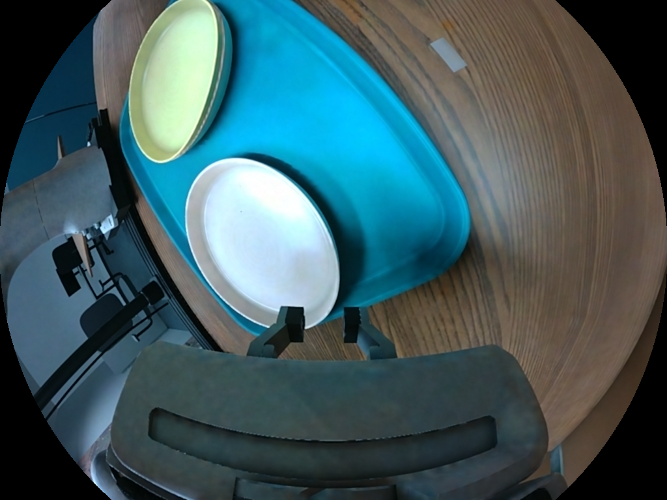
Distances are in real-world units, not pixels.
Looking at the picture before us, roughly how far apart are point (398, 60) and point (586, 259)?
0.731 feet

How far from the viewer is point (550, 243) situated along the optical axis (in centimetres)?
12.6

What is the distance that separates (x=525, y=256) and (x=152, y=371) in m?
0.255

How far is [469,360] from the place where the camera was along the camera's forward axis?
0.285 feet

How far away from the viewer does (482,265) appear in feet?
0.517

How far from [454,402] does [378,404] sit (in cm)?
3.2

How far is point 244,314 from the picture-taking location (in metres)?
0.257

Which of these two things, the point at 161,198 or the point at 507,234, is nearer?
the point at 507,234

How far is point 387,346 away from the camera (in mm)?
109

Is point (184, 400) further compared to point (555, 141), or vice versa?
point (555, 141)

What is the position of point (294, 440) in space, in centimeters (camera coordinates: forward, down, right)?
(6.2, 6.9, -1.4)

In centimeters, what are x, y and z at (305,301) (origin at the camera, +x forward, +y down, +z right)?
(23.3, 5.3, -2.9)

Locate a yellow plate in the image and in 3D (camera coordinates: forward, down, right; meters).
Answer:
[172,111], at (0.172, -0.149, -0.173)

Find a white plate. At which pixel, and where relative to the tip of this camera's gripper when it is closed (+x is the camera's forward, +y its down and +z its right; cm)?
[298,264], offset (6.6, -2.7, -2.7)

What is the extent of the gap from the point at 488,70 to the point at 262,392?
0.719 feet

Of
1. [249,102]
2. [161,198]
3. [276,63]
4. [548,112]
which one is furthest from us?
[161,198]

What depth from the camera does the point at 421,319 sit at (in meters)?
0.202

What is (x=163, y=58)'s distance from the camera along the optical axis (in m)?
0.144

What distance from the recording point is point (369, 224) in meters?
0.173
